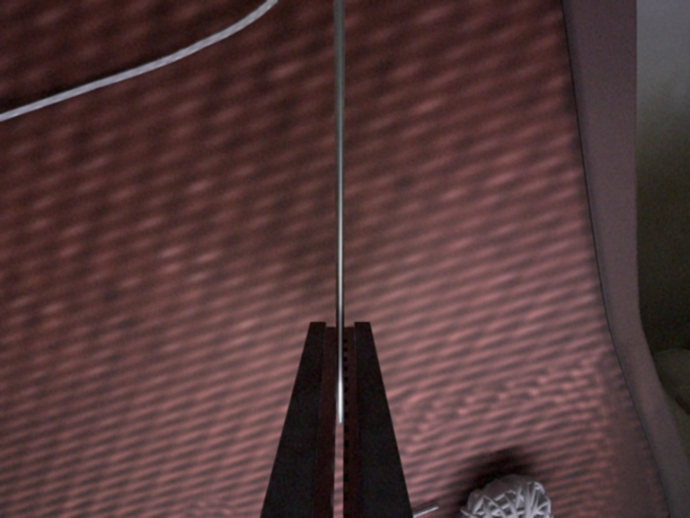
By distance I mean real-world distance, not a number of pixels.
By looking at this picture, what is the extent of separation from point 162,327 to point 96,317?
23 mm

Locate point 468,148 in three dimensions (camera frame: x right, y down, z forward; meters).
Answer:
(0.038, -0.034, 0.142)

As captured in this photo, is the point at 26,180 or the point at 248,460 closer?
the point at 26,180

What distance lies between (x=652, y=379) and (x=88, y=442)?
0.221 m

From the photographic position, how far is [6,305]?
16.3 centimetres

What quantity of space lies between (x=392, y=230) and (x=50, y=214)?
111mm

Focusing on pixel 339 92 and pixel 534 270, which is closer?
pixel 339 92

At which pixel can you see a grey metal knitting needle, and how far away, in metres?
(338, 64), 0.107 metres

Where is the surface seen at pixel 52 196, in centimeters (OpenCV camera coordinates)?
(-9.3, -2.0, 14.8)

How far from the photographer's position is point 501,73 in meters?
0.134

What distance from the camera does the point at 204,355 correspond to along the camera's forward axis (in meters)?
0.171

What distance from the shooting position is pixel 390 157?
143 millimetres

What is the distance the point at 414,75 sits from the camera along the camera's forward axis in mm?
134

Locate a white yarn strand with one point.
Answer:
(66, 93)

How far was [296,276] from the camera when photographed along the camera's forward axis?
159 millimetres

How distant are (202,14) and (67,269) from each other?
0.310 feet

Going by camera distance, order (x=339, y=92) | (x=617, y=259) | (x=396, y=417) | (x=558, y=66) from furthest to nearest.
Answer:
(x=396, y=417) → (x=617, y=259) → (x=558, y=66) → (x=339, y=92)

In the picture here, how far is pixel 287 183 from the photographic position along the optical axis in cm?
14.6

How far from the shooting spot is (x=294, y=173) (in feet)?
0.475
